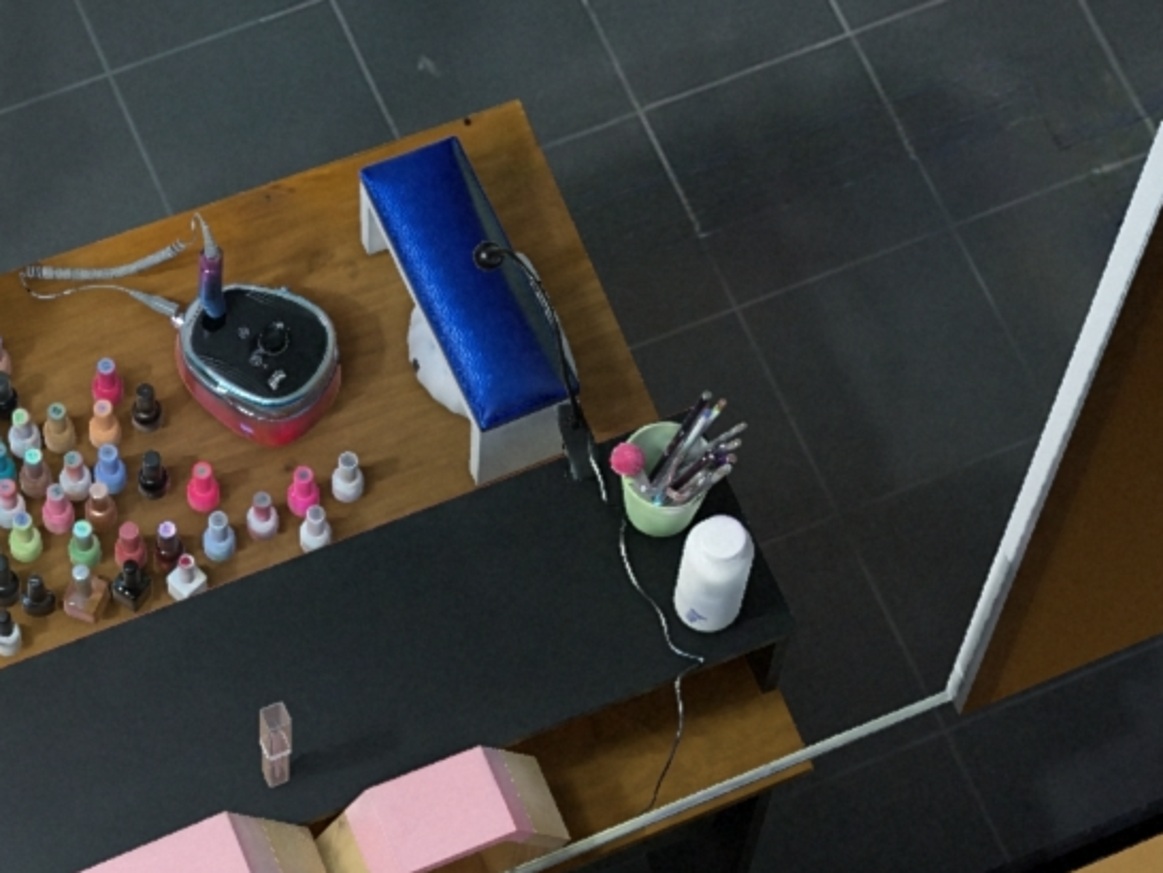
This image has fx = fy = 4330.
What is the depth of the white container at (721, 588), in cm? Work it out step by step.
True span ≈ 6.5 cm
Opposite edges: (679, 570), (745, 584)
Span in the image = √((745 - 679)² + (584 - 570)²) = 67 px
Depth = focal length · true span / span in the image = 4330 · 6.5 / 67 = 420.1 cm
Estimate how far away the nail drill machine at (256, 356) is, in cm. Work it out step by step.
True span ≈ 15.9 cm
Opposite edges: (205, 408), (310, 303)
Span in the image = √((310 - 205)² + (408 - 303)²) = 148 px
Depth = focal length · true span / span in the image = 4330 · 15.9 / 148 = 465.2 cm
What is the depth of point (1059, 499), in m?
3.87
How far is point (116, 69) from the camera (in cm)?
564.3
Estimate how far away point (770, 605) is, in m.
4.29
